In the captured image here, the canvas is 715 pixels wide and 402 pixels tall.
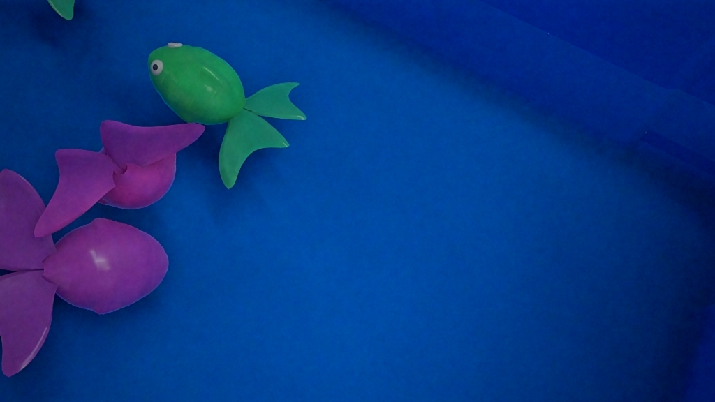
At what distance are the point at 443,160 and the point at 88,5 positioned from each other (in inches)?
4.64

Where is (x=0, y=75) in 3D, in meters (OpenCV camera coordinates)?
(-0.100, -0.035, 0.166)

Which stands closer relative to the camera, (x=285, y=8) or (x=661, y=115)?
(x=661, y=115)

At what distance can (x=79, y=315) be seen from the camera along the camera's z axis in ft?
0.451

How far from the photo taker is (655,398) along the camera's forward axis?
14.4 centimetres

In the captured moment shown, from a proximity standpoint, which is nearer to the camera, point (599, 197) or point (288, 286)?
point (288, 286)

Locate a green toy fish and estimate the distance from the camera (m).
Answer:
[218,96], 0.134 m

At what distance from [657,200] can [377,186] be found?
0.268 feet

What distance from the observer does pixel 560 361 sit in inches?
5.72

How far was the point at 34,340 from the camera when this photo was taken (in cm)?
10.2

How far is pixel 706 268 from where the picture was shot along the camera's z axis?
0.531 ft

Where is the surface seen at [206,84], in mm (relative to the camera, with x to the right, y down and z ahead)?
(-34, -26, 133)

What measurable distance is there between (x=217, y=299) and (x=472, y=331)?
2.48 inches

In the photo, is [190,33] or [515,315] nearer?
[515,315]

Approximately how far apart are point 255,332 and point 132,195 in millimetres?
45

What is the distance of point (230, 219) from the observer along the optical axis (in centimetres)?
15.3

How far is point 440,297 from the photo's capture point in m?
0.150

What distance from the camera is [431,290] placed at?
150mm
